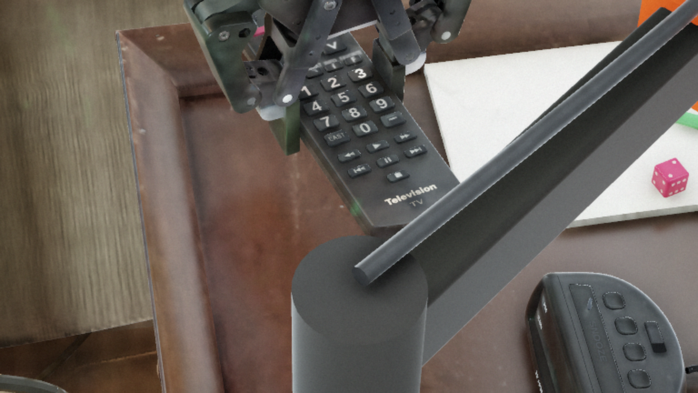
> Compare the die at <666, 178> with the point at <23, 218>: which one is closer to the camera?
the die at <666, 178>
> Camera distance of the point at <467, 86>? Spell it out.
ninety-eight centimetres
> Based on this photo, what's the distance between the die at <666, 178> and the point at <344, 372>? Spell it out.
sixty-one centimetres
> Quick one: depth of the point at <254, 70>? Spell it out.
eighty centimetres
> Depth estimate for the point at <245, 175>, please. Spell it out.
ninety-five centimetres
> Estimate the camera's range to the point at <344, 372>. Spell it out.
thirty-four centimetres
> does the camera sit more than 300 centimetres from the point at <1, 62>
no
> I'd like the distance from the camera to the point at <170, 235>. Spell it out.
eighty-nine centimetres
